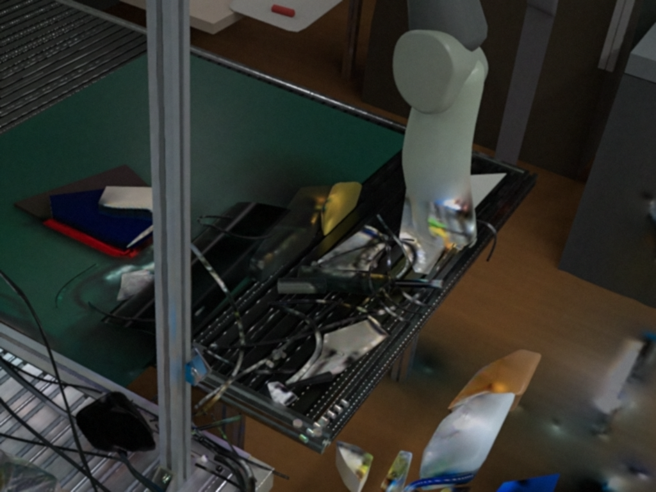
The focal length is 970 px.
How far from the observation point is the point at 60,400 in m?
1.415

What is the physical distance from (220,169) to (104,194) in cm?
28.0

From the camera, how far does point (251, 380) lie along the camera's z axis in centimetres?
154.1

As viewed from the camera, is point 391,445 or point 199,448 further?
point 391,445

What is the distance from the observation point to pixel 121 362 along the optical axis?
5.061 feet

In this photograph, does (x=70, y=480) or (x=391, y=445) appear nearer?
(x=70, y=480)

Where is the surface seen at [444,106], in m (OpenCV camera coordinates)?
(0.202, -0.242, 1.682)

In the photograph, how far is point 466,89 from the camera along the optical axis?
1700mm

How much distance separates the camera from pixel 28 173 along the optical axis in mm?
1930

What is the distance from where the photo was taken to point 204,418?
2.390 metres

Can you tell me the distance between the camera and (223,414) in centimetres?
163.4

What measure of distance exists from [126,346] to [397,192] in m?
0.696

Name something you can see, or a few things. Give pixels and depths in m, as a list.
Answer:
- black chunky gadget [117, 430]: 1.289 m

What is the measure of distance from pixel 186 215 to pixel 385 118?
125.4 cm

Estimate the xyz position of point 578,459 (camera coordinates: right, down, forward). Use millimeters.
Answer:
(621, 527, 2398)

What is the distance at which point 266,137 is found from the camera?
212.5 centimetres

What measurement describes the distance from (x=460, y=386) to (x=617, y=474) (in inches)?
17.62
